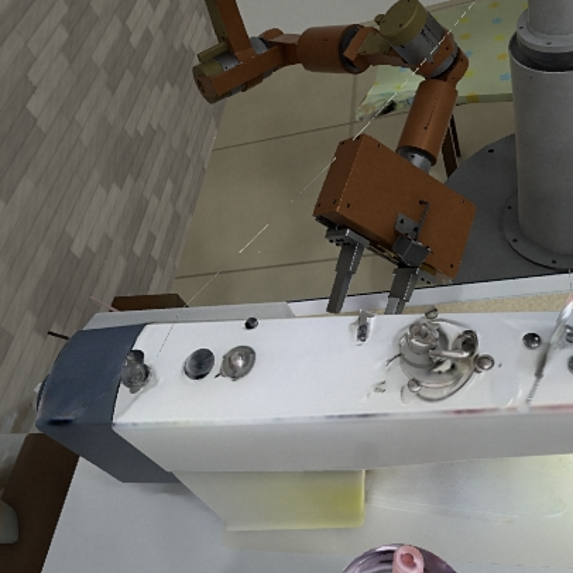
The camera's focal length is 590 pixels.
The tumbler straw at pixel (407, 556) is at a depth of 0.33 meters.
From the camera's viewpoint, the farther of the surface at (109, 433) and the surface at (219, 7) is the surface at (219, 7).
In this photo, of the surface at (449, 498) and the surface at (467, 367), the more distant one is the surface at (449, 498).
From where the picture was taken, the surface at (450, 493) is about 0.56 meters away.
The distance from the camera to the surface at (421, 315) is 0.43 meters.
